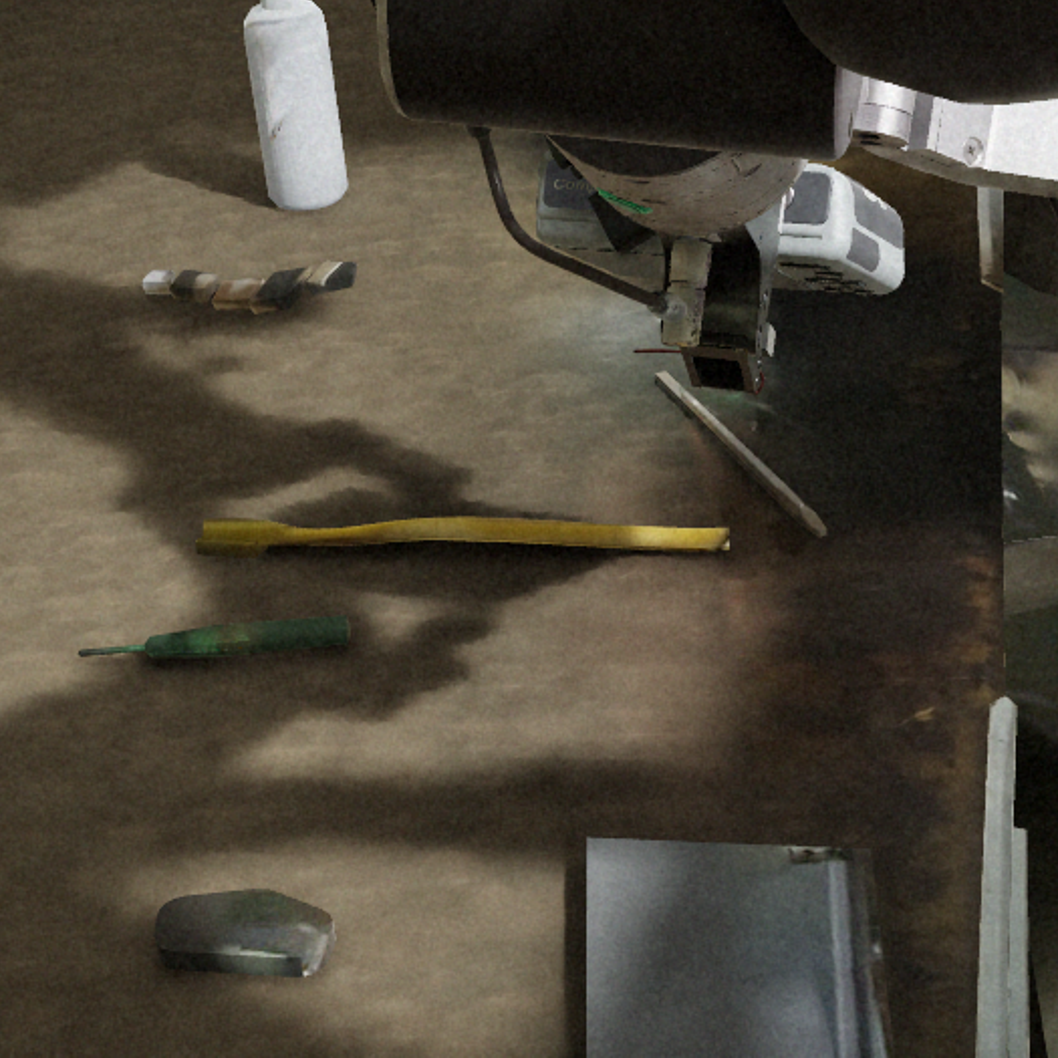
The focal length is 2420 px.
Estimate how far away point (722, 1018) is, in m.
0.617
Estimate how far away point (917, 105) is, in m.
0.487
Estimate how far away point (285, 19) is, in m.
1.131
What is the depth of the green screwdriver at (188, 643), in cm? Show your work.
Real size ≈ 9.3 cm
Endpoints: (79, 654), (350, 627)
Apparent size = sqrt((350 - 79)^2 + (654 - 627)^2) = 272 px
Distance from the camera = focal length * real size / apparent size = 2420 * 9.3 / 272 = 82.7 cm
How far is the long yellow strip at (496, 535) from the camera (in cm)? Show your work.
Real size ≈ 19.3 cm
Endpoints: (197, 538), (729, 534)
Apparent size = sqrt((729 - 197)^2 + (538 - 534)^2) = 532 px
Distance from the camera = focal length * real size / apparent size = 2420 * 19.3 / 532 = 87.8 cm
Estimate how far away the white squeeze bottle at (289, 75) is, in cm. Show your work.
Real size ≈ 3.8 cm
Endpoints: (252, 81), (332, 69)
Apparent size = sqrt((332 - 252)^2 + (81 - 69)^2) = 81 px
Distance from the camera = focal length * real size / apparent size = 2420 * 3.8 / 81 = 113.5 cm
